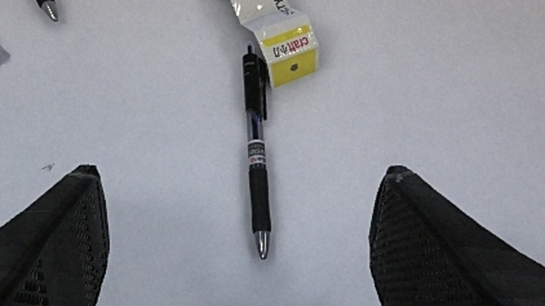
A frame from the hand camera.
Query: Distance from the jaw tips to the surface at (23, 194) along the approach axis?
Result: around 19.0 centimetres
Query: Exercise: find the lateral displacement from the fingertips to the surface at (306, 134).
Result: 4.2 centimetres to the right
Query: What lateral offset separates the surface at (23, 194) from the gripper's fingertips?
Result: 13.1 centimetres to the left
Query: How far does the arm still need to advance before the fingertips are even with the surface at (306, 134)?
Result: around 22.6 centimetres
